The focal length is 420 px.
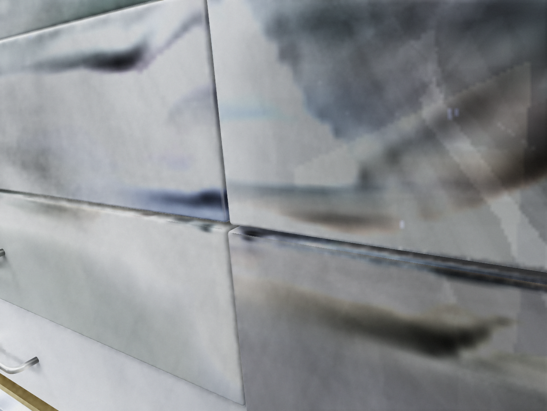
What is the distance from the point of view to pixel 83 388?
0.47m

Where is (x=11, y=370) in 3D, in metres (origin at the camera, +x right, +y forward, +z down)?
(-0.309, 0.496, 0.194)

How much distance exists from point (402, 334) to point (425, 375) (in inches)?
0.94

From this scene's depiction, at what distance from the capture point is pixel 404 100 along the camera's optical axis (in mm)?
190

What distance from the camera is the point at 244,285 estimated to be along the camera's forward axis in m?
0.27

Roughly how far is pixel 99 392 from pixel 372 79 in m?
0.43

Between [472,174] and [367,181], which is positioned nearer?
[472,174]

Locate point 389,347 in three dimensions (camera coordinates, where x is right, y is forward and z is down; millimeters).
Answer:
(62, 224, 76)

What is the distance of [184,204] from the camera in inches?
11.47

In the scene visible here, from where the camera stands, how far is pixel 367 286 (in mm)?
222

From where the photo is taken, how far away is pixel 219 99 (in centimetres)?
24.8

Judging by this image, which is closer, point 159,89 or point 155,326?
point 159,89

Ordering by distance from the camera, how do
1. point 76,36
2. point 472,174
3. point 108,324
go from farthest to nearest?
point 108,324
point 76,36
point 472,174

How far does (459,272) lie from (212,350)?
0.19 m

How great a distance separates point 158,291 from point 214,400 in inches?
3.93

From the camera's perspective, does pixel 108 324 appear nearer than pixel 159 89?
No

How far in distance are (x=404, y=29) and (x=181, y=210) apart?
18.4 cm

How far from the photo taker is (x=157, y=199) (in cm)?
30.5

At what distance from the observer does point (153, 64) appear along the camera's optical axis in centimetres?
27.2

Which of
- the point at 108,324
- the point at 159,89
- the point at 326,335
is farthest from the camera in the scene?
the point at 108,324

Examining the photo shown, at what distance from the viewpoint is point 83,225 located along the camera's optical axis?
1.201 ft

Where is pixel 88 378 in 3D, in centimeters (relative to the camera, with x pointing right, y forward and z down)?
(-20.0, 45.4, 18.7)

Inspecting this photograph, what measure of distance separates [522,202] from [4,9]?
426mm
